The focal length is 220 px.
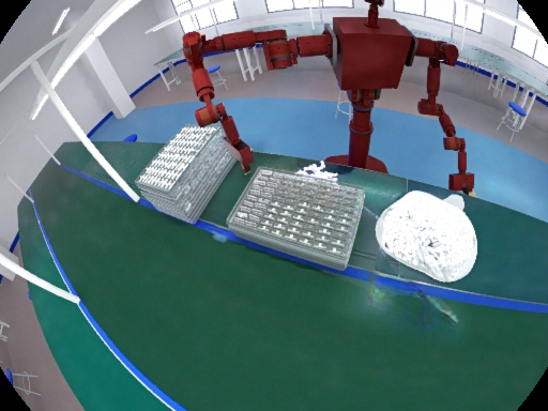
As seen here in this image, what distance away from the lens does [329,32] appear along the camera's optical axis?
632 millimetres

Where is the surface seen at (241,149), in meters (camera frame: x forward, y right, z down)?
(0.754, -0.116, -0.199)

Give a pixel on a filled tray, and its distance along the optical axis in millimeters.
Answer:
(161, 177), 754 millimeters

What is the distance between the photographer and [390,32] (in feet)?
1.829

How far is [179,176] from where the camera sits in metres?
0.732

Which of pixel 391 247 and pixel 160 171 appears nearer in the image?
pixel 391 247

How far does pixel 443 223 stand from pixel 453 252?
0.103 meters

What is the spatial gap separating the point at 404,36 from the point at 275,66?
531 millimetres

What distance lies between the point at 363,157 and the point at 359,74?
577mm

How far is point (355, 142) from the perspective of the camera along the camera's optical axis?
3.833 feet

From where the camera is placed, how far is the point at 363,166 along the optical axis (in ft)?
4.284

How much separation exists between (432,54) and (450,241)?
0.790 metres

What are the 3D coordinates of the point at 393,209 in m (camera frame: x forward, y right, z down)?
(0.674, 0.408, 0.013)

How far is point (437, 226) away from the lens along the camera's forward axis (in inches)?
22.84

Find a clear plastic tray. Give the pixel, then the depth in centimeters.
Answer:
(290, 218), 64.0 centimeters

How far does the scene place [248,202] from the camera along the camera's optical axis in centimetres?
70.4

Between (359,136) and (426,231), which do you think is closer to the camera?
(426,231)

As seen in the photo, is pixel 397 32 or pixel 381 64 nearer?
pixel 397 32

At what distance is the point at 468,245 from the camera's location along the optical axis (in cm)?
50.7
